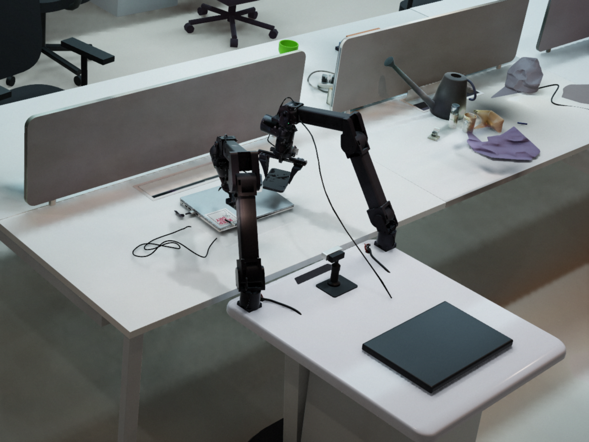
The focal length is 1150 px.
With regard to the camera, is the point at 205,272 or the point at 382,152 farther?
the point at 382,152

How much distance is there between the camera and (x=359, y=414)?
345.3 cm

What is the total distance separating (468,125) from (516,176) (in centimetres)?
34.1

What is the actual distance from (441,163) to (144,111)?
1.193 meters

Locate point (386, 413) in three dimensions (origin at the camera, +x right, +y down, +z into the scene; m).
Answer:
(0.244, 0.510, 3.058)

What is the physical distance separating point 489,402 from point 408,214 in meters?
1.013

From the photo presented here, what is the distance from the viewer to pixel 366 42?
14.875 feet

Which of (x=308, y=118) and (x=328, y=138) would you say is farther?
(x=328, y=138)

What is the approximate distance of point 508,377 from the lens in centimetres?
324.5

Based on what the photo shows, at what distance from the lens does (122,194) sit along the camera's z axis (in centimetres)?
389.7

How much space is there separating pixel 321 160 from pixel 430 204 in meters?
0.458

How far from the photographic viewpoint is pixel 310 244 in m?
3.771

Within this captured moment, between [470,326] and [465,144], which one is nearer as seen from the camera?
[470,326]

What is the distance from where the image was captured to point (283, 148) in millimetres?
3849

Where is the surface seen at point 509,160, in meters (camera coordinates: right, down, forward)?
(0.838, -0.236, 4.488)

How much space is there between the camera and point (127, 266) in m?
3.529

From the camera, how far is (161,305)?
132.96 inches
